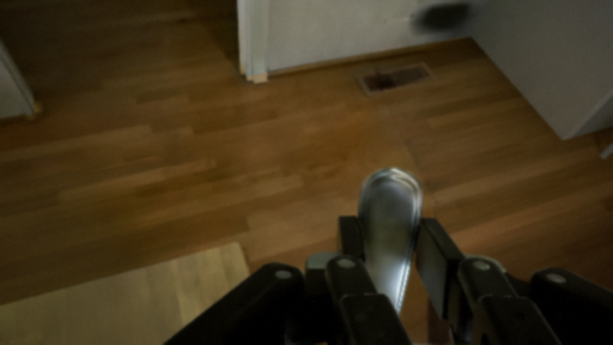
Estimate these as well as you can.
How far does the surface at 562,102 sit from the surface at 406,334?
Options: 100.1 centimetres | 412.0 centimetres | 49.3 centimetres | 203.0 centimetres
203.0 centimetres
Please determine whether the surface at 562,102 is closer to the camera than the surface at 237,304.
Options: Yes | No
No
Distance of the surface at 596,340 relative to the surface at 556,107?
Options: 200.4 centimetres | 386.5 centimetres
200.4 centimetres
What distance is the surface at 556,107 from the camera at?
Options: 182.7 centimetres | 741.1 centimetres | 368.0 centimetres | 90.7 centimetres
182.7 centimetres
The surface at 410,244 or the surface at 596,340: which one is nearer the camera?
Options: the surface at 410,244 | the surface at 596,340
the surface at 596,340
Quick one: depth of the surface at 406,334?
Options: 8.8 centimetres | 25.7 centimetres | 5.1 centimetres | 15.0 centimetres
8.8 centimetres
Looking at this photo, what's the depth of the surface at 559,66?
Options: 107.5 centimetres | 176.5 centimetres
176.5 centimetres
